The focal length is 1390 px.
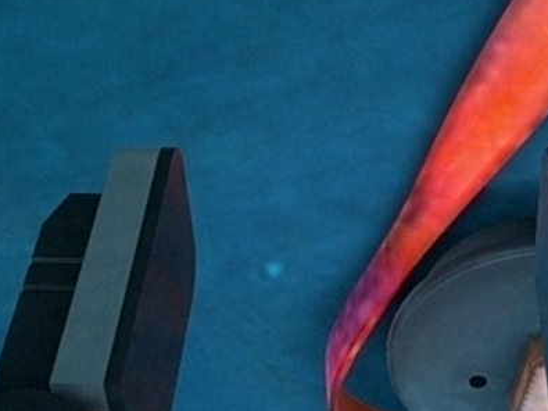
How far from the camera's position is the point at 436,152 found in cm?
24.8

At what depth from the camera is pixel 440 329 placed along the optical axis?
0.261m

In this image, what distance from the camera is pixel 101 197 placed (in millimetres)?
151

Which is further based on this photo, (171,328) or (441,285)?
(441,285)

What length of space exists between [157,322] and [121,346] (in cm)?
1.4

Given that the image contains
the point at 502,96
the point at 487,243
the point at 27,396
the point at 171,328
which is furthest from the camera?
the point at 487,243

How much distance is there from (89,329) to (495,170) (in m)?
0.126

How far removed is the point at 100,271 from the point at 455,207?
0.123m

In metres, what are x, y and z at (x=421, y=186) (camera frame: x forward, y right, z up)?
(0.253, 0.027, 0.003)

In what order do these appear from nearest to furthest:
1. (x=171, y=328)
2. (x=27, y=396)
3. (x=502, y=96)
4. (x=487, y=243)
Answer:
1. (x=27, y=396)
2. (x=171, y=328)
3. (x=502, y=96)
4. (x=487, y=243)

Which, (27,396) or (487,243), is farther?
(487,243)

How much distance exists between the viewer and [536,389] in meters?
0.258

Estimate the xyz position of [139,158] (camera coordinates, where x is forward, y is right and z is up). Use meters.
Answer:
(0.155, -0.015, 0.005)

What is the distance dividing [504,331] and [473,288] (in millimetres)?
13

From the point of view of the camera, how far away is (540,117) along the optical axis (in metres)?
0.235

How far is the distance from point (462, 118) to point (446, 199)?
19mm

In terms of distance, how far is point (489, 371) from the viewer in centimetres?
26.7

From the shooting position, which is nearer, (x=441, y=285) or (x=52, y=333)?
(x=52, y=333)

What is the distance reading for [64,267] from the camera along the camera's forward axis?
0.149 metres

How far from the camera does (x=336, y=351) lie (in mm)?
276

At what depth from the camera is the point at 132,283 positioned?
0.461ft

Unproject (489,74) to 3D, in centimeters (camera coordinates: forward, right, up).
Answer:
(23.5, 3.7, 2.2)
